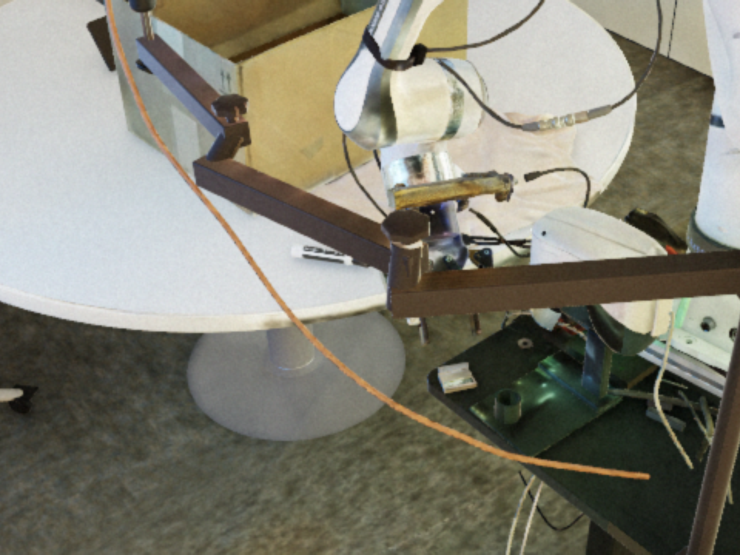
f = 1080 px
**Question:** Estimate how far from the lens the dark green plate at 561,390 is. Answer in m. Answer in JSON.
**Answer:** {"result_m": 1.29}

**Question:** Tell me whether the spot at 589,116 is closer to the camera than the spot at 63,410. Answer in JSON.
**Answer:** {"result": true}

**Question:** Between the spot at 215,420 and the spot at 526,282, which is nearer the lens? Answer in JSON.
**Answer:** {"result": "spot at 526,282"}

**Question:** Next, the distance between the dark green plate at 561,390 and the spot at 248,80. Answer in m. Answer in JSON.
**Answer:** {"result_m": 0.62}

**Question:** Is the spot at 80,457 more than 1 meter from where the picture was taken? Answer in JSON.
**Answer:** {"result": true}

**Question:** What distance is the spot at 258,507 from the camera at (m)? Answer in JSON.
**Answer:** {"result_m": 2.12}

